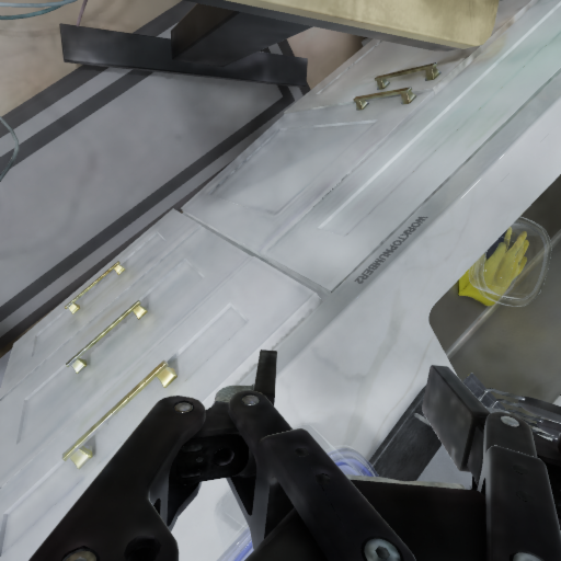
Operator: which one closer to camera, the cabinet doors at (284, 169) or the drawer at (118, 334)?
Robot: drawer
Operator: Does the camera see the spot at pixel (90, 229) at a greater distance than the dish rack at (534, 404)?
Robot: yes
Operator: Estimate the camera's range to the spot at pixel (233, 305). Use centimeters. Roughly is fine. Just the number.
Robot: 52
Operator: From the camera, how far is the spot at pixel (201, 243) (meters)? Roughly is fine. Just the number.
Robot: 0.77
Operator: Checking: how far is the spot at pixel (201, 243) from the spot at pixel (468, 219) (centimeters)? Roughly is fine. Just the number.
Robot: 49
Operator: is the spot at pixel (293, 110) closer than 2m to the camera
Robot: yes
